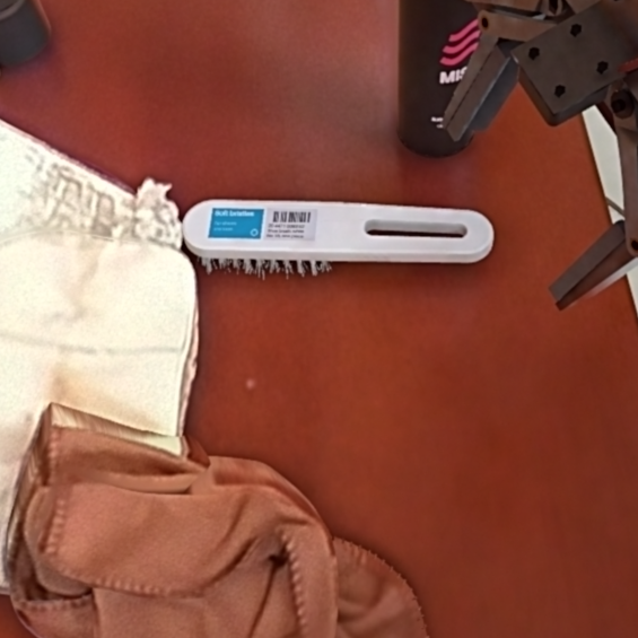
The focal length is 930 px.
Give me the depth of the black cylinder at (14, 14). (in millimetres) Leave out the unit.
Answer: 614
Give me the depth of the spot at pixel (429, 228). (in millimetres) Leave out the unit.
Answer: 537
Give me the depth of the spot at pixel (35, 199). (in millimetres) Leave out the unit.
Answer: 571
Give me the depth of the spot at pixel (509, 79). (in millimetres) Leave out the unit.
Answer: 400
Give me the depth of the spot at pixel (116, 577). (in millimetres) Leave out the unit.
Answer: 421
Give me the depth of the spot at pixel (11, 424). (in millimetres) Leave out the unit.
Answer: 480
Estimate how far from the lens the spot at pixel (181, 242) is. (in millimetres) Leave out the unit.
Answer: 546
